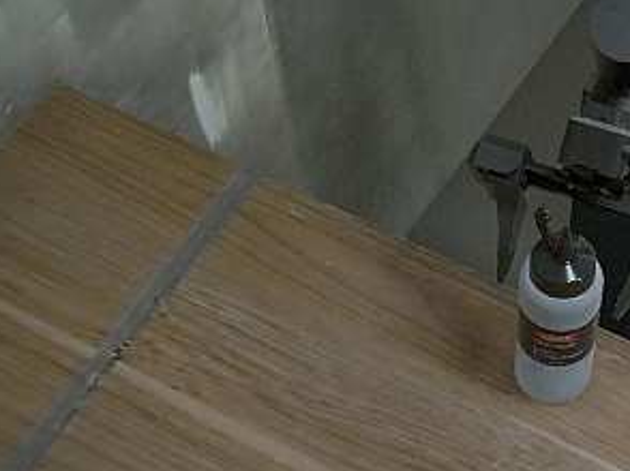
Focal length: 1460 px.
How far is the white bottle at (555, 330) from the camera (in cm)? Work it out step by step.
Physical size ~ 5.9 cm
Endpoints: (516, 328), (595, 333)
Apparent size = sqrt((595 - 516)**2 + (333 - 328)**2) = 79 px
Depth = focal length * physical size / apparent size = 1460 * 5.9 / 79 = 109.0 cm
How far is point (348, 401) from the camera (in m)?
1.149
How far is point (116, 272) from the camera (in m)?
1.217
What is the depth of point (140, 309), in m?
1.196
